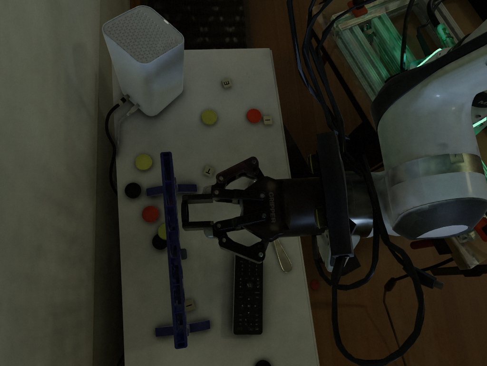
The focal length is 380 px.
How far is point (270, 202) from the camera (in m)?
0.483
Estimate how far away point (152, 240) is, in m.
0.739
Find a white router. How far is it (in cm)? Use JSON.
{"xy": [147, 55], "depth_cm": 61.4}
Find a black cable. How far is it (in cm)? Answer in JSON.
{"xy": [107, 122], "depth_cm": 77.4}
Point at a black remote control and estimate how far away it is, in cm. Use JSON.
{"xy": [248, 285], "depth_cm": 72.4}
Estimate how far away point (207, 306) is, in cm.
73.0
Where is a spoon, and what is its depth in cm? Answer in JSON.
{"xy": [287, 265], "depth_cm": 76.9}
